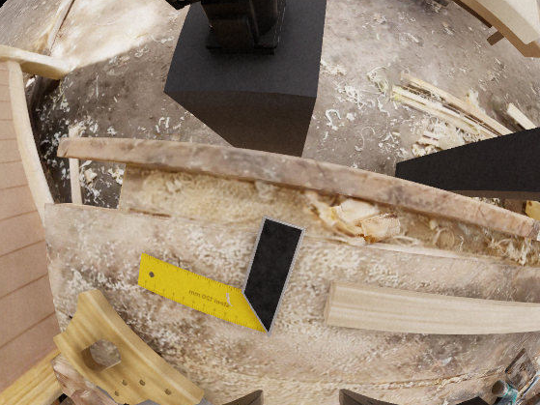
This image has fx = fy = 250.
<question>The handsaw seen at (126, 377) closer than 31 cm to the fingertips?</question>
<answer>Yes.</answer>
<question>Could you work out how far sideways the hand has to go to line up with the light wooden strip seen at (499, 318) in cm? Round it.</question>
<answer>22 to the right</answer>
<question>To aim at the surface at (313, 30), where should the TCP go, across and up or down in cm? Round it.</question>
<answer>1 to the right and 30 up</answer>
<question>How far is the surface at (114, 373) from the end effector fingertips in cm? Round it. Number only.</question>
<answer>20</answer>
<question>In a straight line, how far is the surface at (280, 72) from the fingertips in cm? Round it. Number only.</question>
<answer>26</answer>
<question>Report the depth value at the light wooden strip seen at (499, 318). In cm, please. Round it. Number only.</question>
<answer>20</answer>
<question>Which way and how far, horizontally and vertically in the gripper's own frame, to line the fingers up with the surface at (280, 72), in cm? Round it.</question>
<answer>2 to the left and 25 up</answer>
